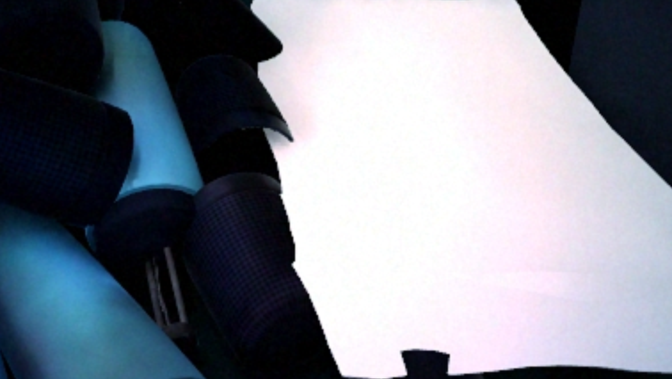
Please tell me the depth of the surface at <297, 40> as seen from the camera. Roughly is fine. Say it as you would aloud. Thirty centimetres
Please tell me the depth of the black cap seen at <240, 209> as seen from the camera. Roughly is fine. Say it as you would aloud. Twenty-one centimetres
Please tell me the depth of the surface at <152, 362> as seen from the camera. Roughly is fine. Say it as you would aloud. Seventeen centimetres
